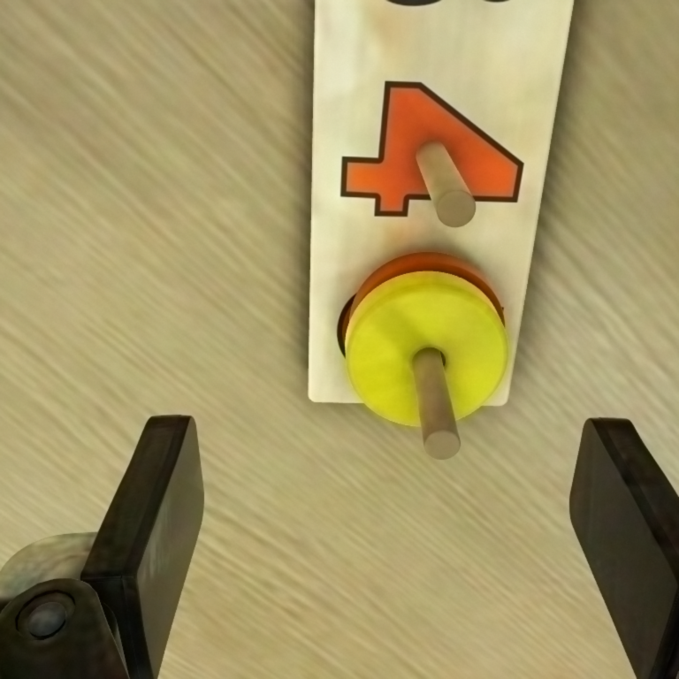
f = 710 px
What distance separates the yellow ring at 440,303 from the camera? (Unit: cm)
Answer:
15.4
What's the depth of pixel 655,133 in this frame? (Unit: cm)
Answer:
17.2
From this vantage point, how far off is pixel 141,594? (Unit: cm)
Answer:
9.0
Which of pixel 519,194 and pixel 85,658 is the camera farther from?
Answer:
pixel 519,194
